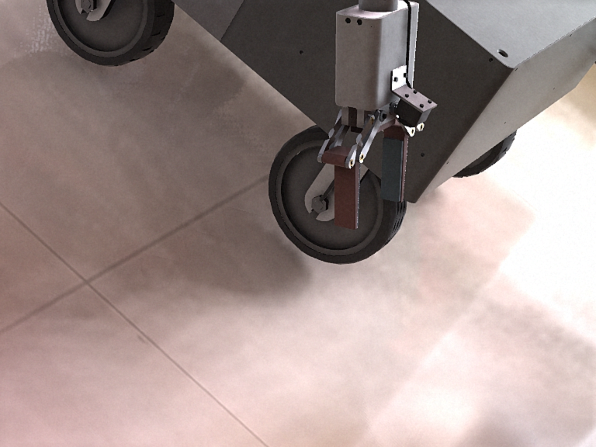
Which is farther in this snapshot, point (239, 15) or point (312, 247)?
point (312, 247)

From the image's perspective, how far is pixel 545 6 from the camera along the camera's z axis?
1.677 meters

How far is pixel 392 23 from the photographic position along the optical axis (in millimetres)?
1280

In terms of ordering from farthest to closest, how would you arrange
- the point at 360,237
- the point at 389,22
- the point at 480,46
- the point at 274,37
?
the point at 360,237, the point at 274,37, the point at 480,46, the point at 389,22

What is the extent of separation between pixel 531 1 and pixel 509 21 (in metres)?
0.087

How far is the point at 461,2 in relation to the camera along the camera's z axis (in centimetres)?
156.5

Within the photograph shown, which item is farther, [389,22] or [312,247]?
[312,247]

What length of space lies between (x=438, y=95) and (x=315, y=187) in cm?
23.3

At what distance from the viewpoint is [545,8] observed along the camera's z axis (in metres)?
1.671

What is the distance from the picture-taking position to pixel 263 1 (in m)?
1.614

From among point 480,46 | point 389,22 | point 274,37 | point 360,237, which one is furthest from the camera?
point 360,237

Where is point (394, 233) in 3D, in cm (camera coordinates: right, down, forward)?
(11.2, 1.1, 174.2)

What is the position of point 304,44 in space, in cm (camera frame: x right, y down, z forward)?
(0.7, -19.2, 160.6)

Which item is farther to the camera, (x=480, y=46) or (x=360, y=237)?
(x=360, y=237)

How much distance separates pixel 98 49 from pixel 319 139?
0.317m

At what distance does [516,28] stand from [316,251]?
14.45 inches

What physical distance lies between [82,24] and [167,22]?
0.363 feet

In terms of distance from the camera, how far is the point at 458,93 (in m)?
1.538

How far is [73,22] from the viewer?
6.049 feet

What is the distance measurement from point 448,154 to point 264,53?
0.234 metres

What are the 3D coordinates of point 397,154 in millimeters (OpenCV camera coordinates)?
(92, -64, 1376)

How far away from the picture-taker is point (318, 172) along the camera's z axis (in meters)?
1.738

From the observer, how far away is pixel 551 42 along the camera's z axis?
160.9 cm
